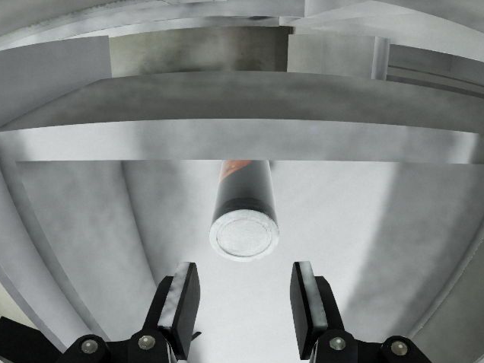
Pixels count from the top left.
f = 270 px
<question>Where do I need to move, side to side and up and down, to be pointing at the small dark shaker seen at (260,184)?</question>
<answer>The horizontal and vertical correction to target the small dark shaker seen at (260,184) is 10mm right and 13mm up.</answer>
<question>Where do I need to move, side to side and up and down, to be pointing at pixel (29,84)?</question>
<answer>The horizontal and vertical correction to target pixel (29,84) is 130mm left and 88mm up.</answer>
<question>Where do I need to move, side to side and up and down, to be pointing at pixel (479,93)?</question>
<answer>The horizontal and vertical correction to target pixel (479,93) is 317mm right and 89mm up.</answer>
<question>Where do I need to move, side to side and up and down, to be pointing at pixel (395,102)?</question>
<answer>The horizontal and vertical correction to target pixel (395,102) is 84mm right and 71mm up.</answer>
<question>Advance the TCP 140mm along its approach direction: would it remain short of the small dark shaker seen at (260,184)?</question>
<answer>no</answer>
<question>how much further forward from the jaw tips to pixel (29,84)</question>
<answer>Along the tool axis, pixel (29,84) sits beyond the tool tip by 42mm.</answer>
